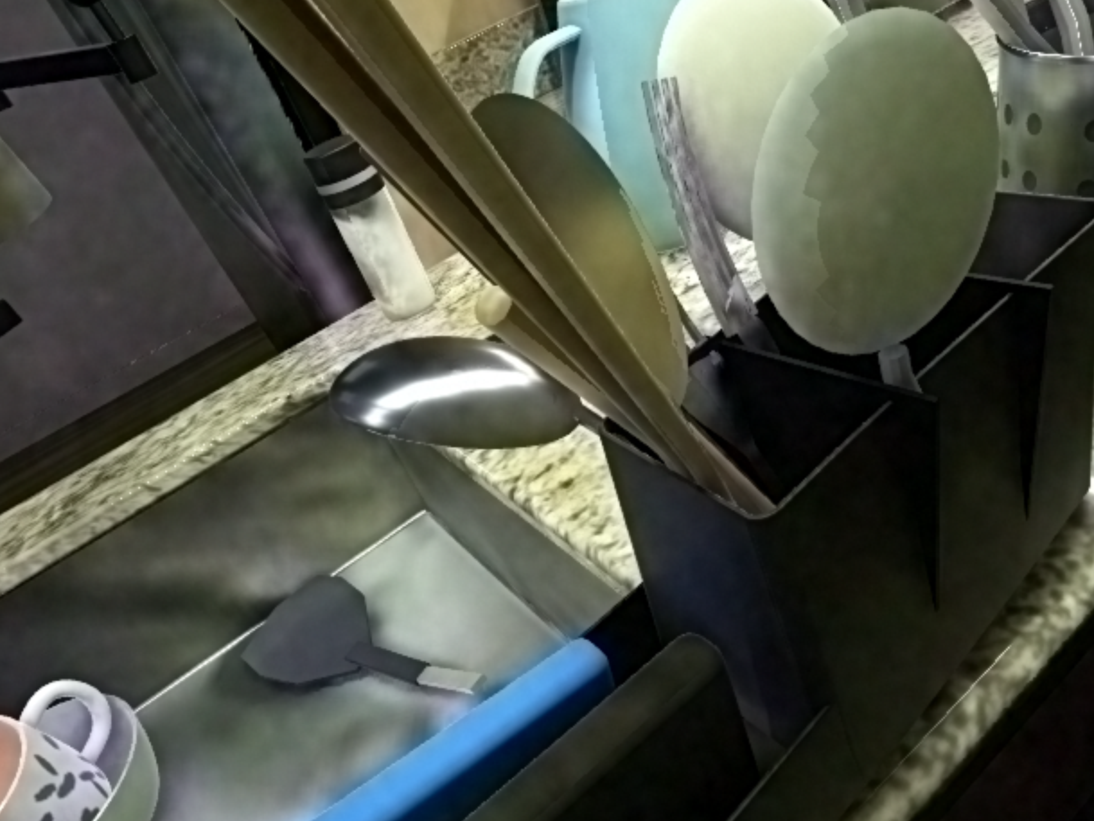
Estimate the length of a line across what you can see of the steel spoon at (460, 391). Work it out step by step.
Physical size ≈ 6.7 cm
Edges: (334, 380), (581, 403)
Size in the image = √((581 - 334)² + (403 - 380)²) = 248 px
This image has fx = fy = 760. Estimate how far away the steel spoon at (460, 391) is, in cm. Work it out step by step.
Distance = focal length · physical size / size in the image = 760 · 6.7 / 248 = 20.5 cm
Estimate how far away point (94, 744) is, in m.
0.51
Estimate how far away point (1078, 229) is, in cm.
23.6
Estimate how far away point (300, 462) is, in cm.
59.2
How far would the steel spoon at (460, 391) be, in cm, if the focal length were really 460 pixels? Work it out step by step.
Distance = focal length · physical size / size in the image = 460 · 6.7 / 248 = 12.4 cm
